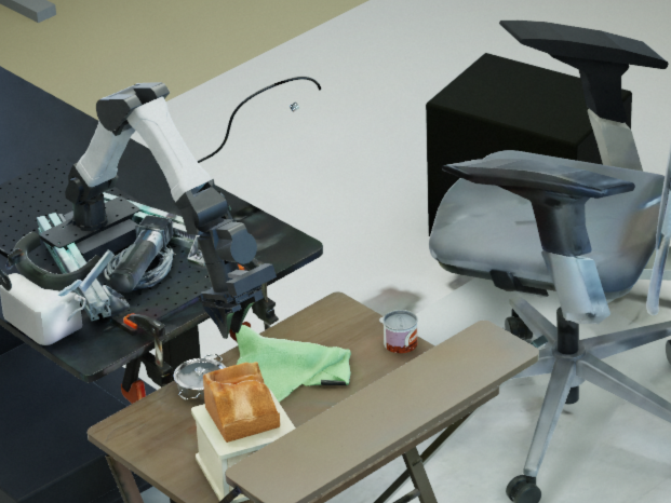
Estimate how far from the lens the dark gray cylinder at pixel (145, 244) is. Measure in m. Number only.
4.62
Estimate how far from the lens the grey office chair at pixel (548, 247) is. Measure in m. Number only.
4.92
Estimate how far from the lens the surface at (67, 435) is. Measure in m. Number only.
5.09
